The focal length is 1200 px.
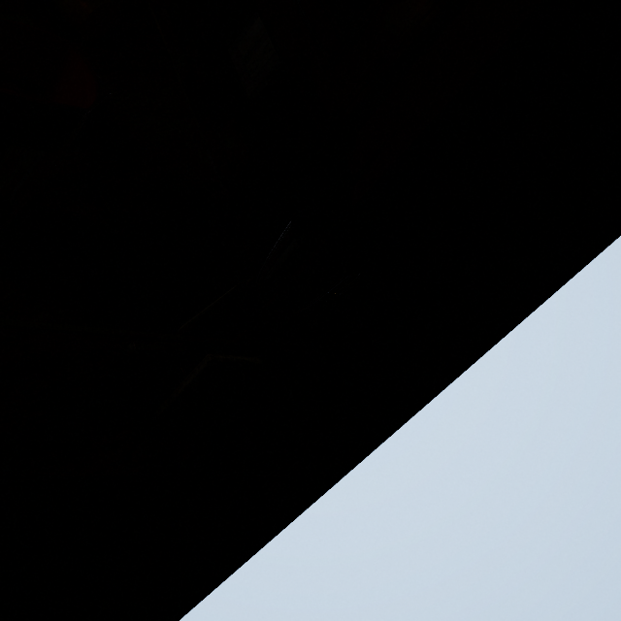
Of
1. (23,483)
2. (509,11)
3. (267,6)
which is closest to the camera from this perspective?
(509,11)

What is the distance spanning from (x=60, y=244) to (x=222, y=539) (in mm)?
508

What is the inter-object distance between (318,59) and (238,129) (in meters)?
0.76

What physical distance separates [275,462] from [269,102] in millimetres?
590

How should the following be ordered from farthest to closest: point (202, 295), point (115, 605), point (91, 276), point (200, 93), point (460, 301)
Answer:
point (200, 93), point (115, 605), point (202, 295), point (91, 276), point (460, 301)

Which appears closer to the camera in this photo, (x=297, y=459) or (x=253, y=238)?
(x=297, y=459)

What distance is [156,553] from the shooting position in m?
1.77

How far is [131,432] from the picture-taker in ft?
5.00

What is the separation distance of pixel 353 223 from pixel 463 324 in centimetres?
26.2

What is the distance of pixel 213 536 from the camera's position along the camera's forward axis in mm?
1791

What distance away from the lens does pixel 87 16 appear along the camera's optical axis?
1.94m

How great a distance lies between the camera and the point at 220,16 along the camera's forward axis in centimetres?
201.4

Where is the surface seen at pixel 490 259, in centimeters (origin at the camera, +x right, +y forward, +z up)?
(22.8, 152.3, 6.4)

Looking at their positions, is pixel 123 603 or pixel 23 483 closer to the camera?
pixel 23 483

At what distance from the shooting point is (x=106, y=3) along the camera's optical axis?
78.69 inches

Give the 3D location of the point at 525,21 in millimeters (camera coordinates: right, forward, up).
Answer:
(184, 1030, 247)

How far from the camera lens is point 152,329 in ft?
5.46

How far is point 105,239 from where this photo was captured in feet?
5.64

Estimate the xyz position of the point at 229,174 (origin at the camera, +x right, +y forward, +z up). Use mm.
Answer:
(-132, 1957, 222)

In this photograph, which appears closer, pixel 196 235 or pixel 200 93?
pixel 196 235

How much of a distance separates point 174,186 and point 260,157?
14.3 cm

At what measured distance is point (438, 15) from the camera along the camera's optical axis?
109.2cm

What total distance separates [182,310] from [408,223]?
349 millimetres
